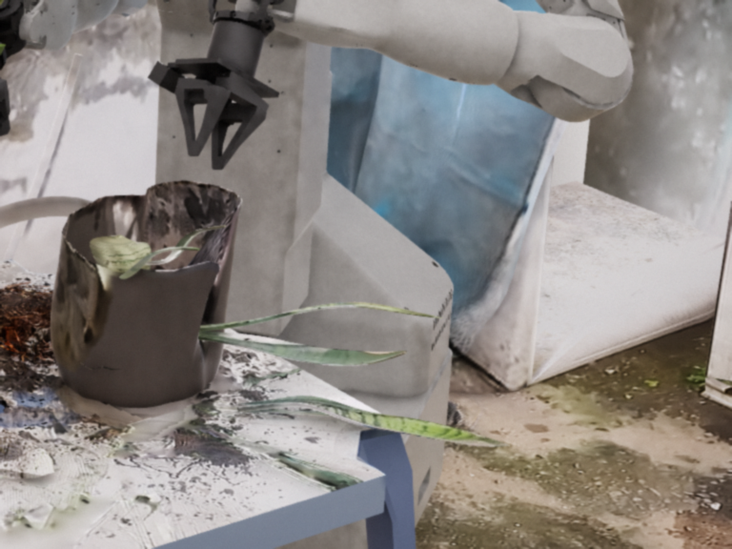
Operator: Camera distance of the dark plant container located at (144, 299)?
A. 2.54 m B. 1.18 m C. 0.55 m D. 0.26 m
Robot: A.
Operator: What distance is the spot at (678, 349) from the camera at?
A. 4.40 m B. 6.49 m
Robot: A.
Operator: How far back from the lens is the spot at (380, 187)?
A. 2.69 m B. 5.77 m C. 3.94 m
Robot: C.
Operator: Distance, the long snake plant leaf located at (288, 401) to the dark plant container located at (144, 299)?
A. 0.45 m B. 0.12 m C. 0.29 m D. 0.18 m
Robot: D.
